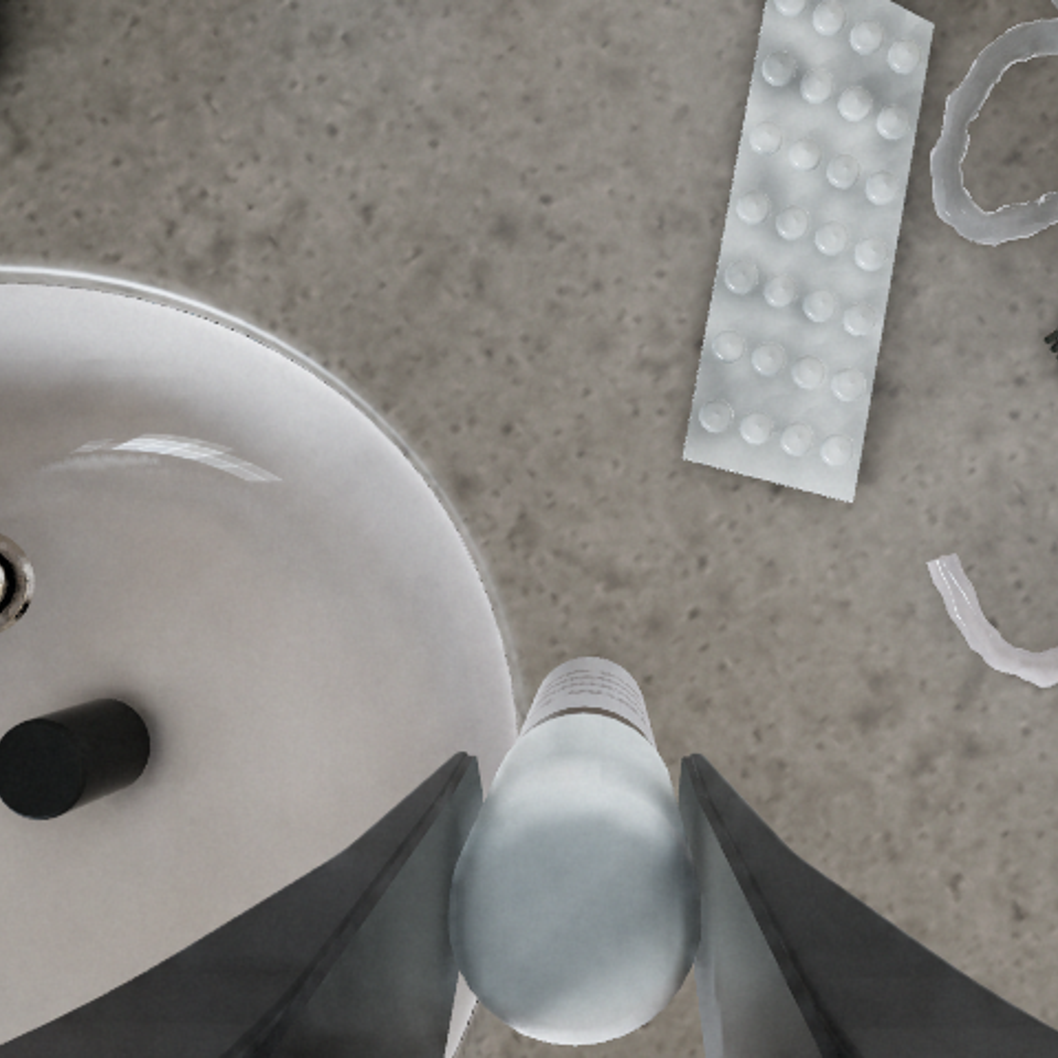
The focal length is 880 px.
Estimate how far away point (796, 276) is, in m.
0.256
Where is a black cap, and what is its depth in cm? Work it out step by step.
Pixel: (47, 750)
Edges: (55, 710), (86, 804)
Apparent size = sqrt((86 - 55)^2 + (804 - 710)^2) = 99 px
True size: about 4.1 cm
Distance = focal length * true size / apparent size = 880 * 4.1 / 99 = 36.4 cm
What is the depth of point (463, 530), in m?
0.261
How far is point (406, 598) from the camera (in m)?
0.364
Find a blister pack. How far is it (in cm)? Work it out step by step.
Pixel: (818, 378)
Edges: (725, 225), (894, 255)
Apparent size = sqrt((894 - 725)^2 + (255 - 225)^2) = 172 px
True size: about 5.0 cm
Distance = focal length * true size / apparent size = 880 * 5.0 / 172 = 25.6 cm
